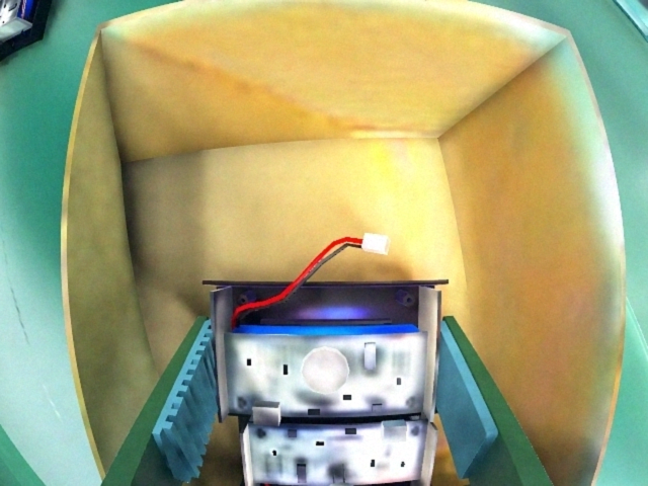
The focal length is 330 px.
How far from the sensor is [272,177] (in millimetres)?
137

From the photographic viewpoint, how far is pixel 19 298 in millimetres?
135

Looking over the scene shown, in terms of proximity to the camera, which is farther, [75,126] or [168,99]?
[168,99]

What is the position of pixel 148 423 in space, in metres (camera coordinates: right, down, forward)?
(-0.039, 0.041, 0.058)

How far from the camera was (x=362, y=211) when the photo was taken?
13.7cm

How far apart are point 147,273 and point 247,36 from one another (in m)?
0.108

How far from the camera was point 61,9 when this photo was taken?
14.8 centimetres

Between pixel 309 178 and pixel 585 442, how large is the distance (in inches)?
5.80

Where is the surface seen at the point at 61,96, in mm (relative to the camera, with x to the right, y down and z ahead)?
(-164, -91, 143)

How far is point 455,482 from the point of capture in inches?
5.08

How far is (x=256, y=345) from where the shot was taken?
0.100 metres

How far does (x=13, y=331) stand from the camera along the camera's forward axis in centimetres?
13.4

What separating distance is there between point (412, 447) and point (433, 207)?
0.328 ft

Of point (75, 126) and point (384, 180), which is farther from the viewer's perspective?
point (384, 180)

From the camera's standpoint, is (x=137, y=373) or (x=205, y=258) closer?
(x=137, y=373)

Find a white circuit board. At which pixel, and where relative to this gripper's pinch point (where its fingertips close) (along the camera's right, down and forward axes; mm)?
(379,387), offset (18, 12, -4)

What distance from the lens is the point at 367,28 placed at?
82 millimetres
